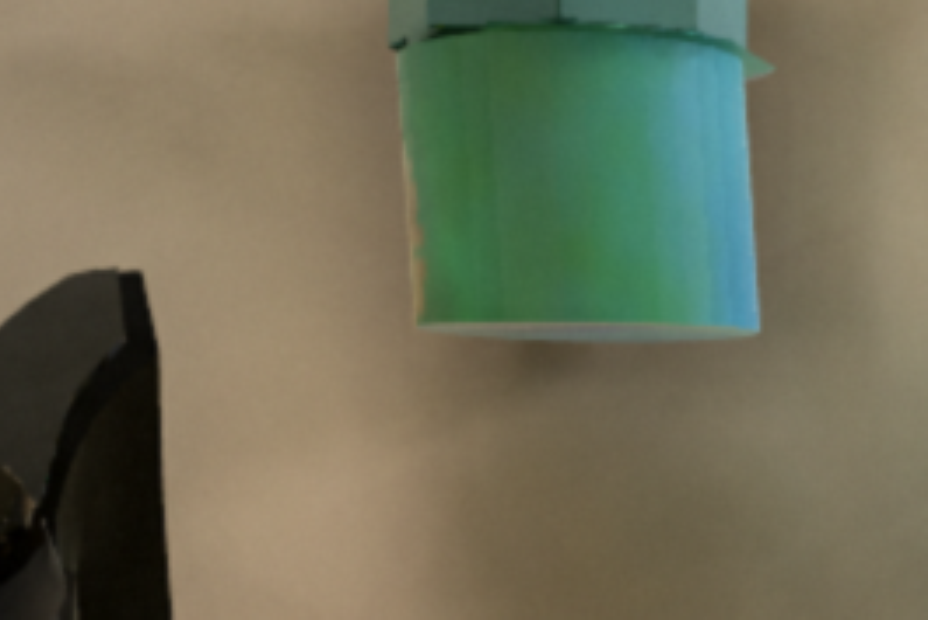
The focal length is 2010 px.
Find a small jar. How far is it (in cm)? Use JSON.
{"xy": [590, 152], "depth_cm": 14.5}
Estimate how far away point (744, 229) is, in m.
0.152
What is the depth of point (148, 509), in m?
0.116
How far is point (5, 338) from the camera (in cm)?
11.6
